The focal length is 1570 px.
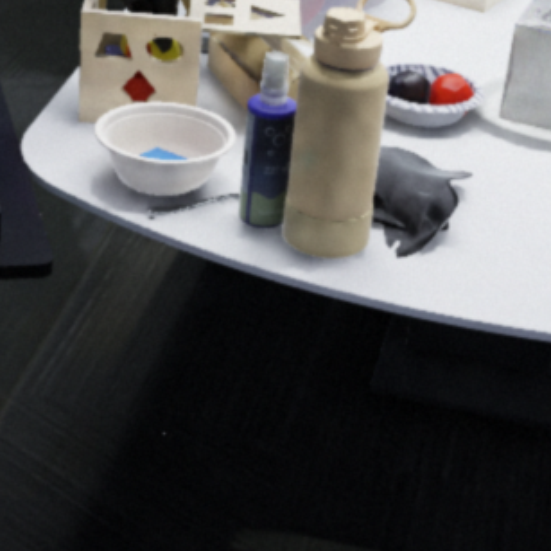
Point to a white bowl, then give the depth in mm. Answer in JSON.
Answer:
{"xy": [189, 126], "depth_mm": 1783}

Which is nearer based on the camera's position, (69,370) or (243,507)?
(243,507)

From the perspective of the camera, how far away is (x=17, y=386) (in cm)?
266.2

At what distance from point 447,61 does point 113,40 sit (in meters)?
0.474

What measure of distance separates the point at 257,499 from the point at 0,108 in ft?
2.804

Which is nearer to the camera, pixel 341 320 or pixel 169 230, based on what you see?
pixel 169 230

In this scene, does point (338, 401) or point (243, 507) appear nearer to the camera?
point (243, 507)

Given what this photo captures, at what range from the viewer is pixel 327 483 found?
250.6 centimetres

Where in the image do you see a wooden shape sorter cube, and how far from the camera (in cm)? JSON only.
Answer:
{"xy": [104, 83], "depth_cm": 183.4}

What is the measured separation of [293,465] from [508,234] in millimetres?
927

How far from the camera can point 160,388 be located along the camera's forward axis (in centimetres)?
269.4

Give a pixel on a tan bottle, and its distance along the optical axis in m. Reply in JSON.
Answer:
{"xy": [334, 121], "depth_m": 1.547}

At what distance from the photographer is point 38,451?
8.244 feet

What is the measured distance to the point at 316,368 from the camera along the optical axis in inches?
109.84

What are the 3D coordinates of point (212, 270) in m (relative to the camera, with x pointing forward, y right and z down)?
(3.058, -0.123, -0.011)

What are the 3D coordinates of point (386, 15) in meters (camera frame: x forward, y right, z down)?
(2.266, 0.161, -0.378)

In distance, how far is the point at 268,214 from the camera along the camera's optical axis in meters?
1.660

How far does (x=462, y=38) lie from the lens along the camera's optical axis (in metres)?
2.212

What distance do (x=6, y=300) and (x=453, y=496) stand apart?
92.4 cm

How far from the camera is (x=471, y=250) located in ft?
5.486
